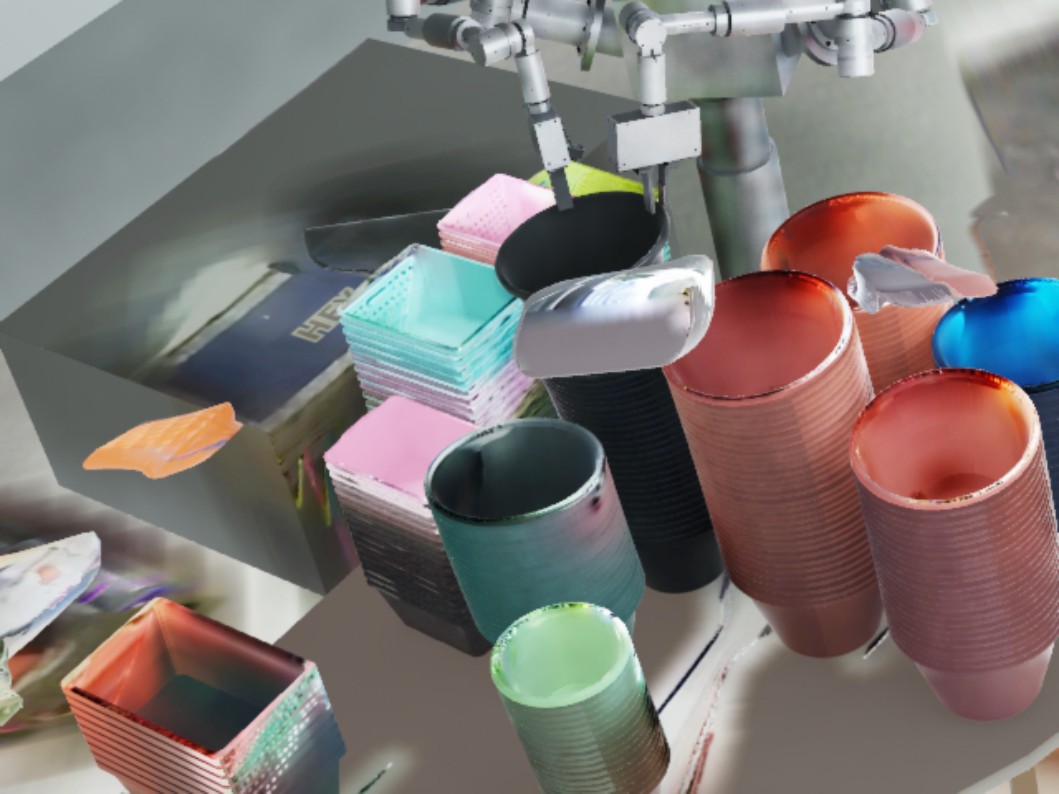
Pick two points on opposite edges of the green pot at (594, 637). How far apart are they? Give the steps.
Physical span ≈ 21.8 cm
Edge pixels: (493, 677), (628, 632)
Span in the image = √((628 - 493)² + (677 - 632)²) = 142 px
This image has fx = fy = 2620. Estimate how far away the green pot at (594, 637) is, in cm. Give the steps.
Depth = focal length · physical span / span in the image = 2620 · 21.8 / 142 = 402.2 cm
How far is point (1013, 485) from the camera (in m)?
3.90
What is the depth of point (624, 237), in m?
4.44
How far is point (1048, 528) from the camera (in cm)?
402.6
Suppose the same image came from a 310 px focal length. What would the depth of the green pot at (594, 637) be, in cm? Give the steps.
Depth = focal length · physical span / span in the image = 310 · 21.8 / 142 = 47.6 cm
